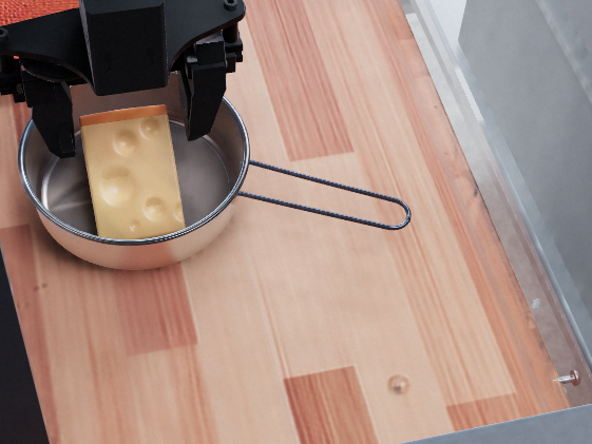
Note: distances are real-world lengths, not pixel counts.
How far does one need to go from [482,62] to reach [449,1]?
111 mm

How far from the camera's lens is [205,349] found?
1.661 feet

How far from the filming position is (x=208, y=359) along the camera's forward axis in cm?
50.4

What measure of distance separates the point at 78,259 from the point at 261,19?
167 millimetres

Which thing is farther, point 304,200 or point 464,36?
point 464,36

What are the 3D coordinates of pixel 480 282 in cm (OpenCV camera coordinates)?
(8.0, 2.6, 53.3)

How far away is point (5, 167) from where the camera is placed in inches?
21.91

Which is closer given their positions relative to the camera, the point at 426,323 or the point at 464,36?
the point at 426,323

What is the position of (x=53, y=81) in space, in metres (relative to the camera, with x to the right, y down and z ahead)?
(-0.096, -0.056, 0.485)

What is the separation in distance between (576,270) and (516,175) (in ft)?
0.373

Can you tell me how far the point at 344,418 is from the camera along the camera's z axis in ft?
1.611

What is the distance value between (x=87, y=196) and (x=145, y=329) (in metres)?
0.074

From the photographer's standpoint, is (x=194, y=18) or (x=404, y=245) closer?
(x=194, y=18)

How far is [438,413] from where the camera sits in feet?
1.622

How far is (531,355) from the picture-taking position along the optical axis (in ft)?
1.680

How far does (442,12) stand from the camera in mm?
1154

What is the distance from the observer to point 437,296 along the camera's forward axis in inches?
20.75
